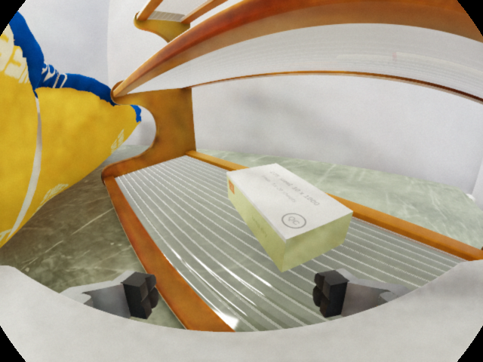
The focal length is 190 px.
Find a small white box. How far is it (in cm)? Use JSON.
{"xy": [283, 222], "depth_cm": 11.6}
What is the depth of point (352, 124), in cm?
32.9
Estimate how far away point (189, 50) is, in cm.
7.8
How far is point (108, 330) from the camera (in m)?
0.026
